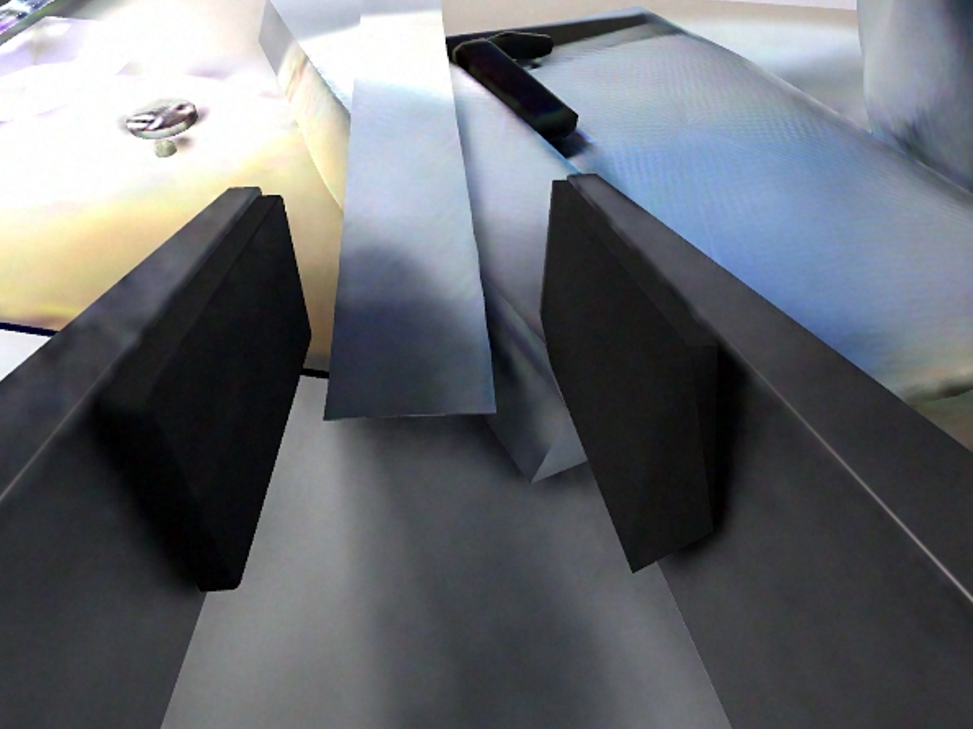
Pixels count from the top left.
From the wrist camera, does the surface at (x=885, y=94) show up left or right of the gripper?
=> Right, judging by the image.
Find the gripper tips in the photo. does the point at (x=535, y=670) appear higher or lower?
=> The point at (x=535, y=670) is lower in the photo.
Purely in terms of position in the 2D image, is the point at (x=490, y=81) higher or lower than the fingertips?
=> The point at (x=490, y=81) is higher in the 2D image.
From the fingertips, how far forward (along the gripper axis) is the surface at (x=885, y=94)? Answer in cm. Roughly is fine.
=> About 4 cm along the axis.
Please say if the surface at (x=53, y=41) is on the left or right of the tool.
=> Left.
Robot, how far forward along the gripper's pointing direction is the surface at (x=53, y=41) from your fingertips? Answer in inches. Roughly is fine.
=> It's 5 in.
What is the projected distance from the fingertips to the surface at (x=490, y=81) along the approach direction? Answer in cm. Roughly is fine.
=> Still 6 cm.
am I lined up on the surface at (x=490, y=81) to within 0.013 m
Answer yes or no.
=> no
